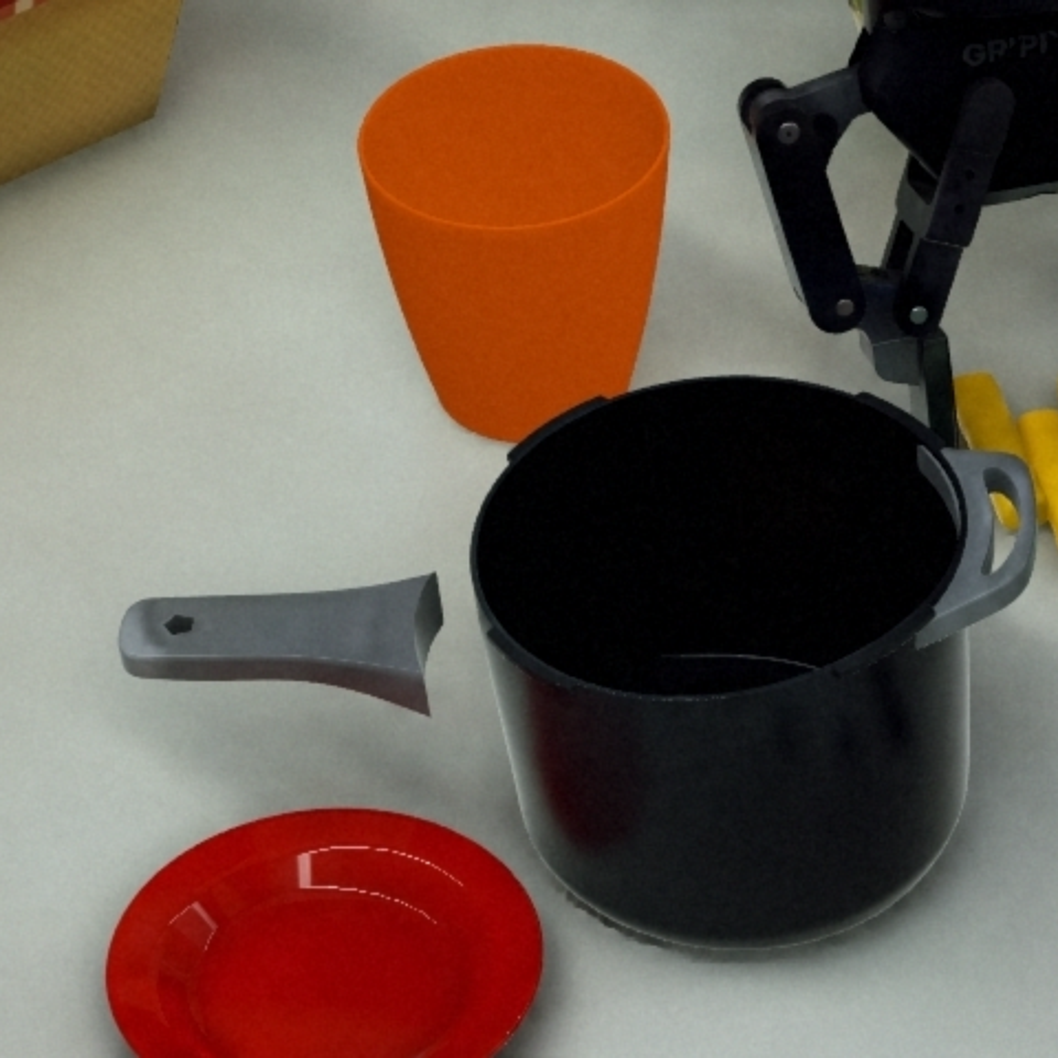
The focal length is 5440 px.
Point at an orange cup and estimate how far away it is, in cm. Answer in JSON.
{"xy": [532, 320], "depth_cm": 134.5}
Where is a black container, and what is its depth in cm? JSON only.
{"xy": [814, 776], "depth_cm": 120.3}
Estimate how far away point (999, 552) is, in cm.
134.7
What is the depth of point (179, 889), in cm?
124.9
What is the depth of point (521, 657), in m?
1.203
